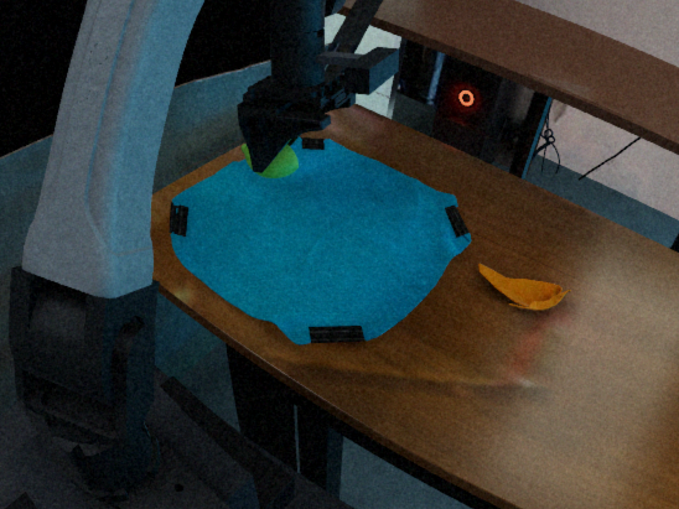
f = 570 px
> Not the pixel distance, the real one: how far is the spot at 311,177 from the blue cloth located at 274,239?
approximately 5.1 inches
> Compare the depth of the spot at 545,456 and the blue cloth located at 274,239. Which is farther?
the blue cloth located at 274,239
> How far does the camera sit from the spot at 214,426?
approximately 19.8 inches
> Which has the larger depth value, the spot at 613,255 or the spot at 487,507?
the spot at 613,255
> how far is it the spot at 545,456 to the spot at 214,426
approximately 11.6 inches
